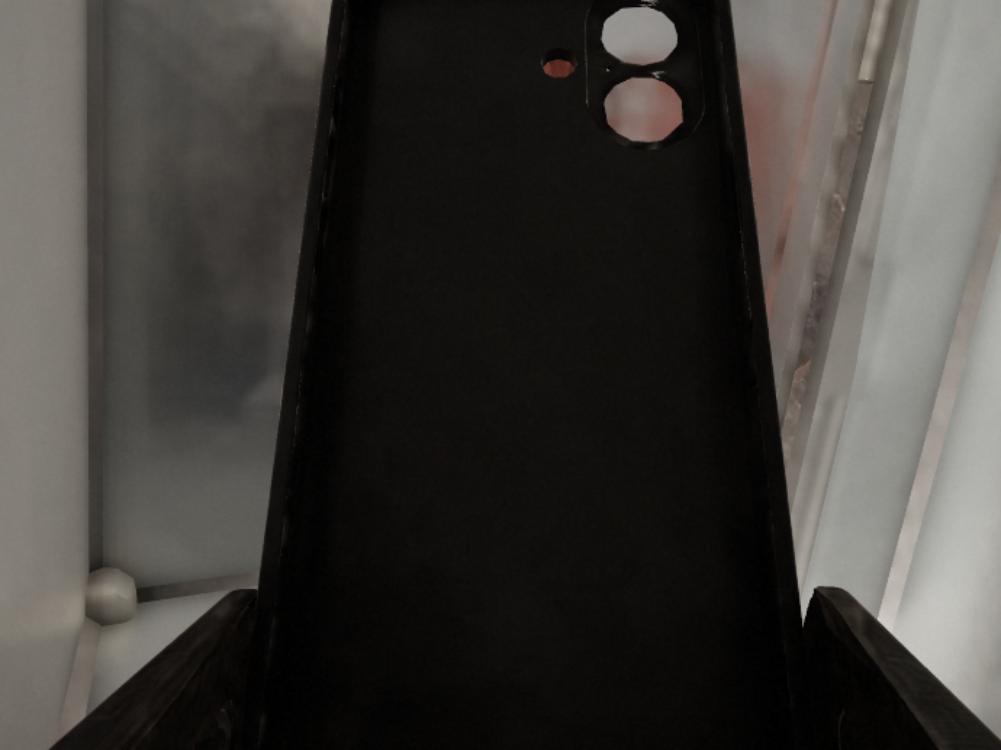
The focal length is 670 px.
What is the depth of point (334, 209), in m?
0.121
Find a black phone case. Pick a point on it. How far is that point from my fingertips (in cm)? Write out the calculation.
Where the fingertips would meet: at (524, 637), depth ≈ 9.5 cm
Black phone case: at (604, 691), depth ≈ 9.6 cm
Forward = object depth − fingertip depth = 9.6 − 9.5 = 0.1 cm
Right of the fingertips ≈ 1.1 cm
Down from the fingertips ≈ 0.8 cm
Straight-line distance = √(forward² + right² + down²) = √(0.1² + 1.1² + 0.8²) = 1.4 cm
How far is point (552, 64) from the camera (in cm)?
22.7
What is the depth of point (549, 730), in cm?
9.4
